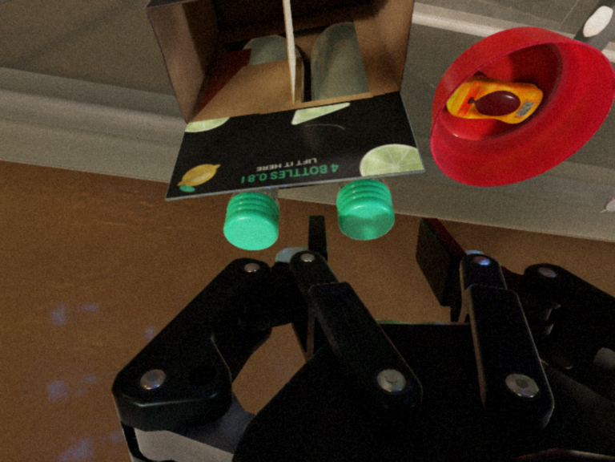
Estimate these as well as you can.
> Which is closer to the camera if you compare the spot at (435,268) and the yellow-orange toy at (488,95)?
the spot at (435,268)
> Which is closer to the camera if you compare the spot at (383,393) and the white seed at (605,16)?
the spot at (383,393)
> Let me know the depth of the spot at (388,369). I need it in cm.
about 7.4 centimetres
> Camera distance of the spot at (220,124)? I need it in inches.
about 7.4 inches
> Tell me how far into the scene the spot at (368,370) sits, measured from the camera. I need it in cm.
about 7.4 centimetres
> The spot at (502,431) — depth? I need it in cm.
about 6.9 centimetres
